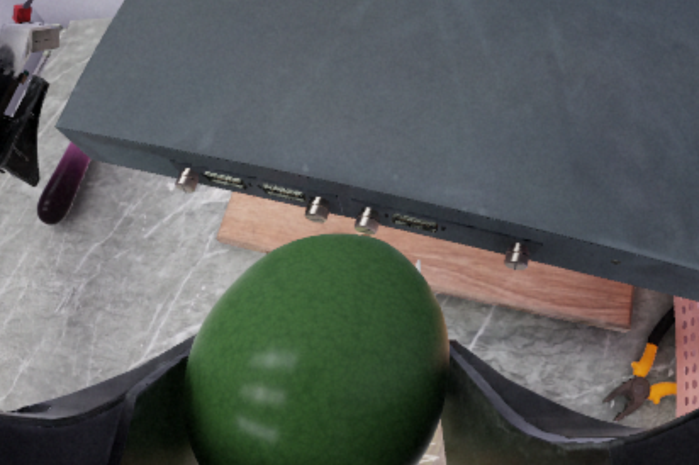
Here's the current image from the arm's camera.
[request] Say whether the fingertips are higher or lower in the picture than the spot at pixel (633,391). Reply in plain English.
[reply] In the picture, the fingertips appear higher than the spot at pixel (633,391).
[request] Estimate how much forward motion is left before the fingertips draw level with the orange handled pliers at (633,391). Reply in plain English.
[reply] Still 12.5 cm.
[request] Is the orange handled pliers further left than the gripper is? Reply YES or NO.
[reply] NO
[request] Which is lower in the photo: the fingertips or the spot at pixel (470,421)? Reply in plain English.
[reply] In the photo, the spot at pixel (470,421) appears lower than the fingertips.
